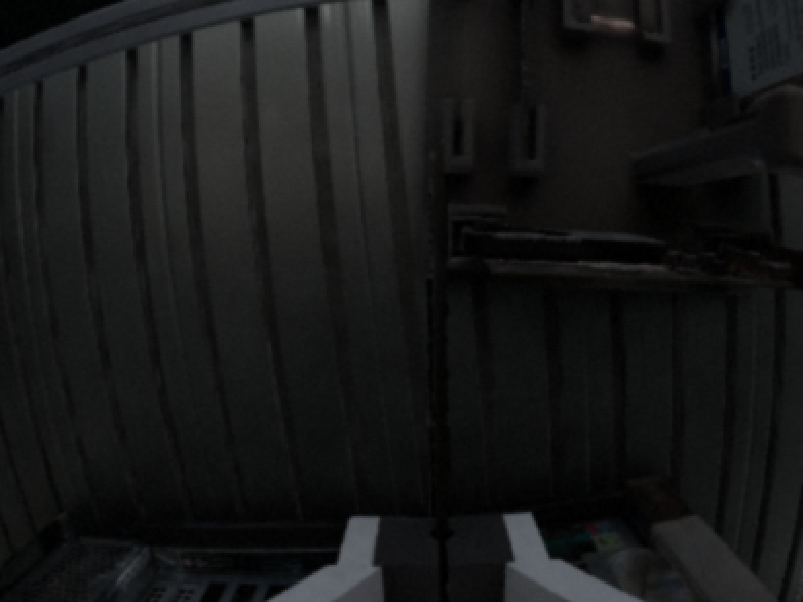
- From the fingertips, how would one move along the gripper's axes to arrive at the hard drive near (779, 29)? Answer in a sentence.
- The TCP reaches the hard drive after a tool-frame translation of 16.9 cm to the right, 16.5 cm up and 12.8 cm forward.
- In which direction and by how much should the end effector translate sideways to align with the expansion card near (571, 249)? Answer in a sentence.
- With respect to the gripper tips, the lateral displacement of the expansion card is 5.6 cm to the right.
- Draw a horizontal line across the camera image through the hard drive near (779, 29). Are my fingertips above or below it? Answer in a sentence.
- The fingertips appear below the hard drive near (779, 29) in the camera image.
